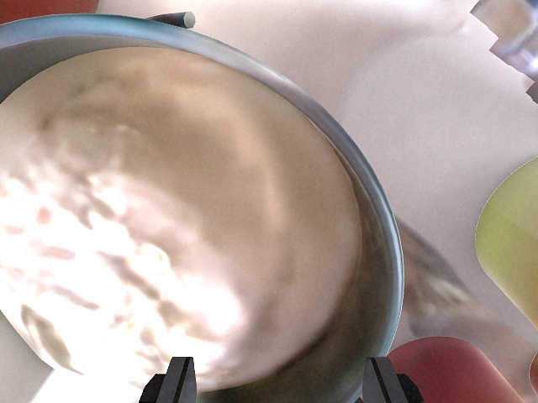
Q: Which is closer to the gripper's fingertips, pixel (4,205) or pixel (279,126)?
[A] pixel (4,205)
[B] pixel (279,126)
A: B
Q: alignment move for pixel (199,113)?
[A] left 2 in, down 3 in
[B] right 2 in, down 3 in
[C] right 2 in, up 3 in
[D] left 2 in, up 3 in
A: D
